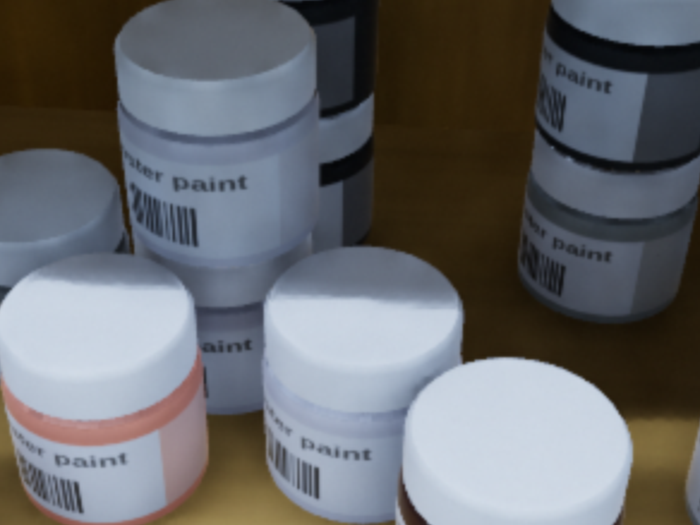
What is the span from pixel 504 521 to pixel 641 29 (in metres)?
0.132

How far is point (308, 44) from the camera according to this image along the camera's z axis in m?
0.283

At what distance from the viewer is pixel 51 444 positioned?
0.284m

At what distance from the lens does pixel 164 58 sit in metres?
0.276

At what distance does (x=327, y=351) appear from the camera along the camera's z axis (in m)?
0.277

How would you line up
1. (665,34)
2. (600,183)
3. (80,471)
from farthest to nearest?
(600,183) > (665,34) > (80,471)

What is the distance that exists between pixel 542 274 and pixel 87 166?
13.4 centimetres

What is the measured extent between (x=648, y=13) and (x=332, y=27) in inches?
3.27

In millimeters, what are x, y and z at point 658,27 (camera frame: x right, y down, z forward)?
(75, -57, 308)

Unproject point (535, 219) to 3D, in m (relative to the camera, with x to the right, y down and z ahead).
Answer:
(0.053, -0.012, 0.360)

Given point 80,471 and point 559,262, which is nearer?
point 80,471

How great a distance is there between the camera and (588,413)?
0.263 meters

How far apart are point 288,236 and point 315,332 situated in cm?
2.9

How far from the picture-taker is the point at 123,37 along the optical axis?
0.285 meters

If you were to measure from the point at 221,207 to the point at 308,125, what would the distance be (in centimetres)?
2.8

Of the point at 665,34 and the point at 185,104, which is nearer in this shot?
the point at 185,104

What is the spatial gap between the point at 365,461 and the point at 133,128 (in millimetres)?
94

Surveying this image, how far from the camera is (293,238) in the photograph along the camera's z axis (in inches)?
11.91

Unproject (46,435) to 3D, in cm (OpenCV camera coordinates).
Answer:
(-6.9, 3.9, 28.2)

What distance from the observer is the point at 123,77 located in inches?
11.01

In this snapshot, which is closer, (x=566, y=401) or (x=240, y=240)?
(x=566, y=401)

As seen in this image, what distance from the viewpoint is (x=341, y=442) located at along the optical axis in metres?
0.287

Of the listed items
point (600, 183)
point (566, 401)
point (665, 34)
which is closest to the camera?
point (566, 401)
